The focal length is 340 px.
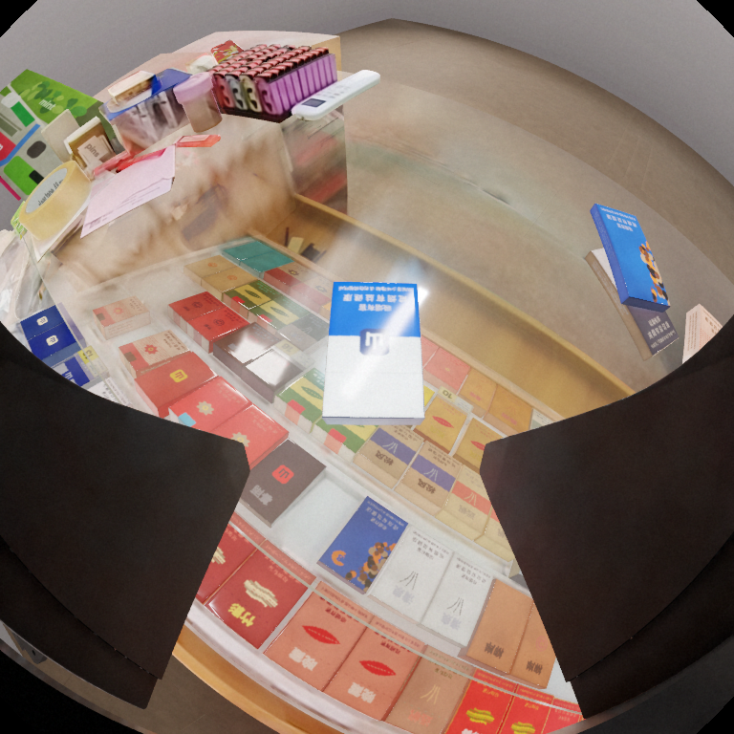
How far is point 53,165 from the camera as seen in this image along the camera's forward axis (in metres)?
0.300

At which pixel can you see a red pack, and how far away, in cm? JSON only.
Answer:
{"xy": [243, 595], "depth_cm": 21.3}

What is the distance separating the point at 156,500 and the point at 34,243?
0.501 m

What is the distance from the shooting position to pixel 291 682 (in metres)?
0.183

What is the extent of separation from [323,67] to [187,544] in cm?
45.9

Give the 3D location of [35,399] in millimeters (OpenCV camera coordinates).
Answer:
(-40, 4, 27)

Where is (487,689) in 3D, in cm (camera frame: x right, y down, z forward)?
(10.8, 28.8, 19.2)

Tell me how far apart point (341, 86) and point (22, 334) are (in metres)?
0.553

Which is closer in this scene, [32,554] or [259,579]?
[32,554]

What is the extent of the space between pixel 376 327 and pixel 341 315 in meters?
0.021

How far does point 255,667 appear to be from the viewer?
0.604 feet

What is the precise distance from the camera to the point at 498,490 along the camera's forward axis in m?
0.083

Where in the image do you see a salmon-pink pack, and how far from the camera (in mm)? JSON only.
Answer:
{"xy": [374, 690], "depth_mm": 180}

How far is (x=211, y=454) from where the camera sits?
0.074 m

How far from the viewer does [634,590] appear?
31mm

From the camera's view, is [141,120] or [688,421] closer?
[688,421]

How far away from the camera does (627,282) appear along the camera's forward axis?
0.661ft

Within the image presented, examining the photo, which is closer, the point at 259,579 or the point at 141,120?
the point at 259,579

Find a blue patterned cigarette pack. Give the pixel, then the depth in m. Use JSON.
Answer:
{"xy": [621, 245], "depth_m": 0.214}

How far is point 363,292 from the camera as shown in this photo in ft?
0.662
